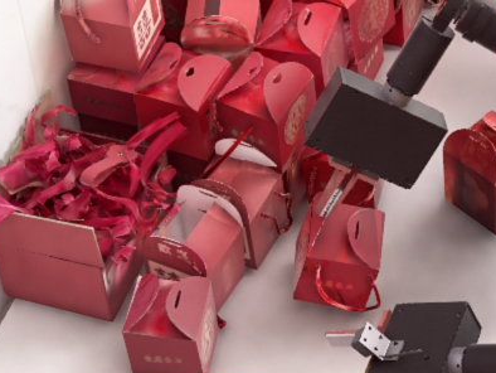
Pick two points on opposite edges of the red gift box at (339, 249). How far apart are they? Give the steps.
Actual size ≈ 12.4 cm
Endpoints: (335, 307), (343, 204)
Apparent size = sqrt((343 - 335)^2 + (307 - 204)^2) = 103 px
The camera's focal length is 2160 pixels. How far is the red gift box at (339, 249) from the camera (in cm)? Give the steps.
Depth = focal length * actual size / apparent size = 2160 * 12.4 / 103 = 260.0 cm
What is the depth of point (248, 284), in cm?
265.5
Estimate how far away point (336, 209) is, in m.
2.589
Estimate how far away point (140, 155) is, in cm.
266.0
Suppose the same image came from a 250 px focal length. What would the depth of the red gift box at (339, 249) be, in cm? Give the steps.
Depth = focal length * actual size / apparent size = 250 * 12.4 / 103 = 30.1 cm
